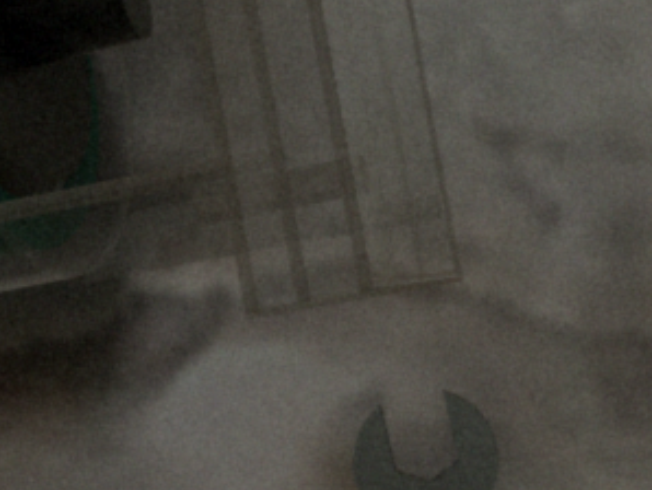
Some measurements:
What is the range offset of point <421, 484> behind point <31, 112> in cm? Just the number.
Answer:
3.1
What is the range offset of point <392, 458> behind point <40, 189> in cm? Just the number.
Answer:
3.3
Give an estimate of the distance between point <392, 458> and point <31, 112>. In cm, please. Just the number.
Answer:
8.2
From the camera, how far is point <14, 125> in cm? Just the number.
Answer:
15.3
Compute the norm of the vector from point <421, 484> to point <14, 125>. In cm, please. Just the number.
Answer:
8.8
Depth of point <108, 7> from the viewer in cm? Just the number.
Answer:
15.3
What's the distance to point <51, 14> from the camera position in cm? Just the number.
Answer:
15.4
